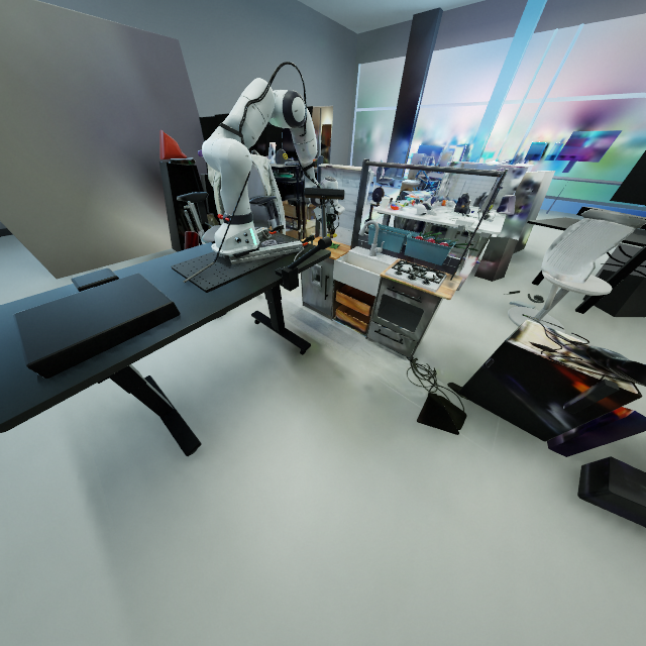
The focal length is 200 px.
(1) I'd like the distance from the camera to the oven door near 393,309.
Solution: Approx. 52.1 inches.
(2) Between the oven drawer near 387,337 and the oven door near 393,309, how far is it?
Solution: Approx. 9.1 inches.
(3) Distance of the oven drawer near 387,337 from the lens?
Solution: Approx. 57.1 inches.
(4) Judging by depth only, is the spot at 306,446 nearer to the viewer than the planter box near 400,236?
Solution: Yes.
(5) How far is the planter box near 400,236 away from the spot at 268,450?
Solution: Approx. 55.7 inches.
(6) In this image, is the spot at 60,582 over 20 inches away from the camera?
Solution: Yes.
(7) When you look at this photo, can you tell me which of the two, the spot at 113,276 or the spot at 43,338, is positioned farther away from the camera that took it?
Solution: The spot at 113,276.
